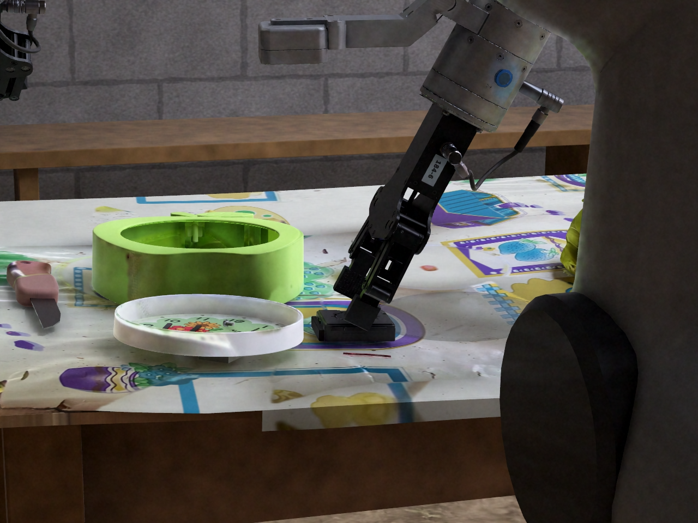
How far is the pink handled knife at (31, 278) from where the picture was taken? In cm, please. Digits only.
107.0

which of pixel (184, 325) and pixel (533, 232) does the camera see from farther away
pixel (533, 232)

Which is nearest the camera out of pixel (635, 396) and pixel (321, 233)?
pixel (635, 396)

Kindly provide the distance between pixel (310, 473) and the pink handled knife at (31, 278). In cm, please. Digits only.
28.0

